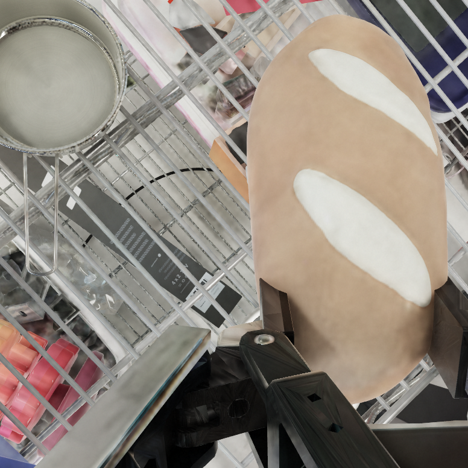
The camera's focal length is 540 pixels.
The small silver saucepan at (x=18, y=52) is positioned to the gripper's left.
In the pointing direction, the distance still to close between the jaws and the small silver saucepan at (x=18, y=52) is 21.4 centimetres.
